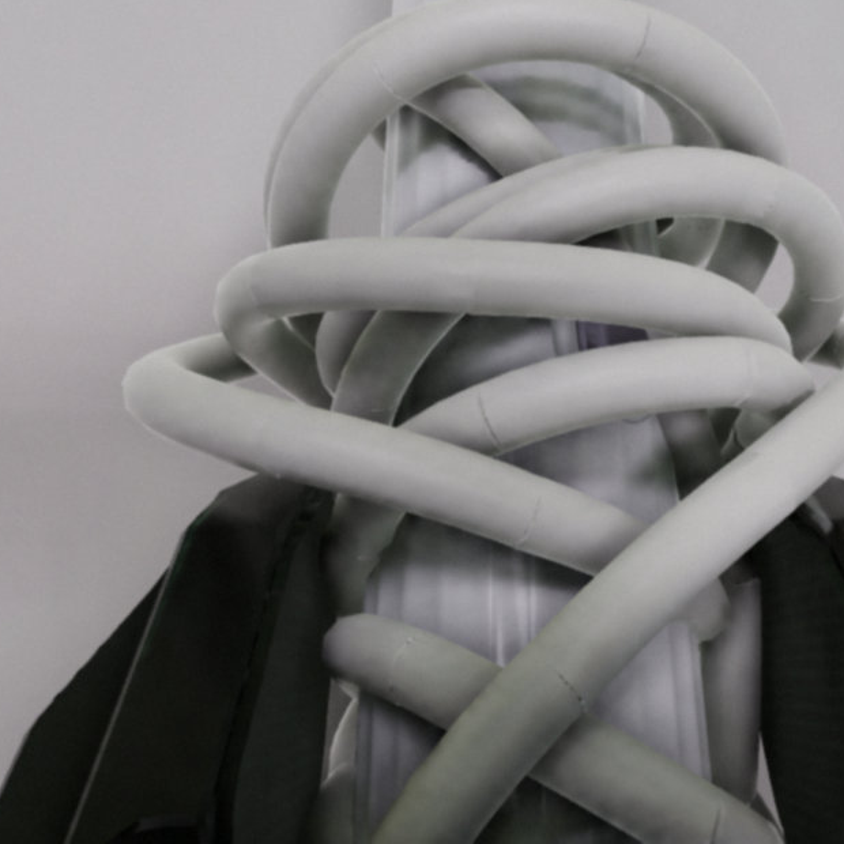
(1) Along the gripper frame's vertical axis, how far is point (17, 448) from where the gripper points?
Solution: Down by 0.015 m
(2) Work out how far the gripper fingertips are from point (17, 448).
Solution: Approximately 0.077 m
